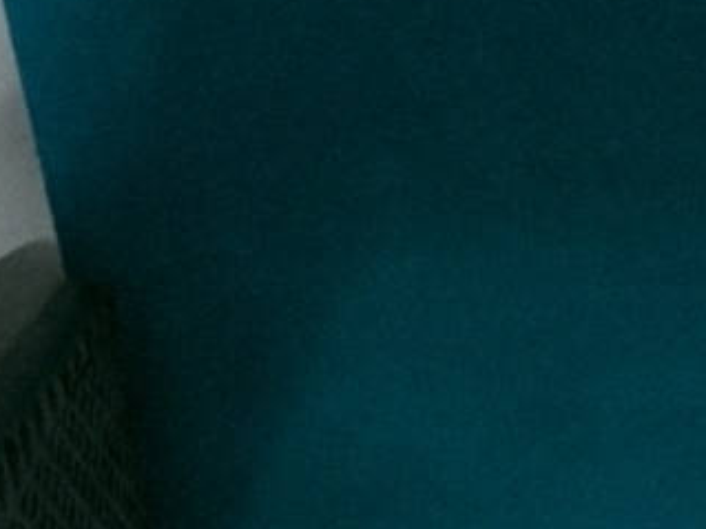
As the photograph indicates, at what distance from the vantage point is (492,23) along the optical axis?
80 mm

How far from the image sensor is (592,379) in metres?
0.09

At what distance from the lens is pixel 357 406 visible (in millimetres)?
95

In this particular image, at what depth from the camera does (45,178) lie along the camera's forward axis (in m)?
0.09

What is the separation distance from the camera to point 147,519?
10.1 centimetres
